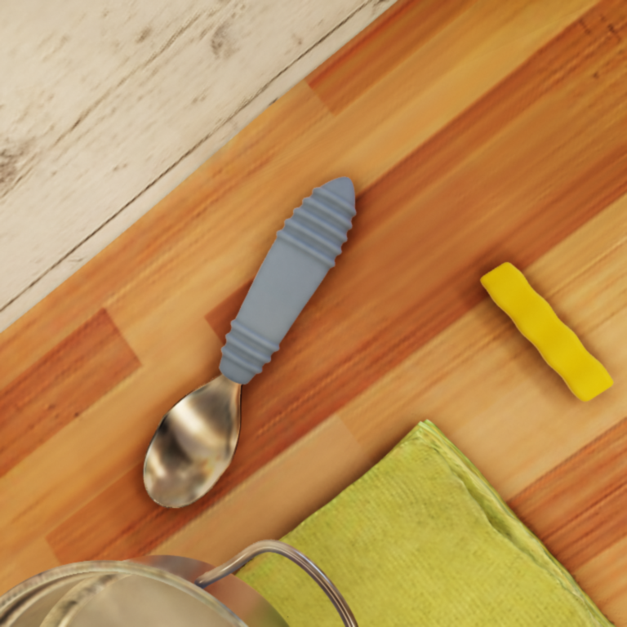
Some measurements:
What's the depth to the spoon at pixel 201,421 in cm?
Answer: 22.9 centimetres
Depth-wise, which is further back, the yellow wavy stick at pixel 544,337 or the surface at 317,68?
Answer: the surface at 317,68
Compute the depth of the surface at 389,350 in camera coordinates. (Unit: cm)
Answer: 22.0 centimetres
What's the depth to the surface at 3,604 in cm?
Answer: 14.4 centimetres
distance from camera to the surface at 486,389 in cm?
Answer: 21.3 centimetres
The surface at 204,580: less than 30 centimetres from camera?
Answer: yes
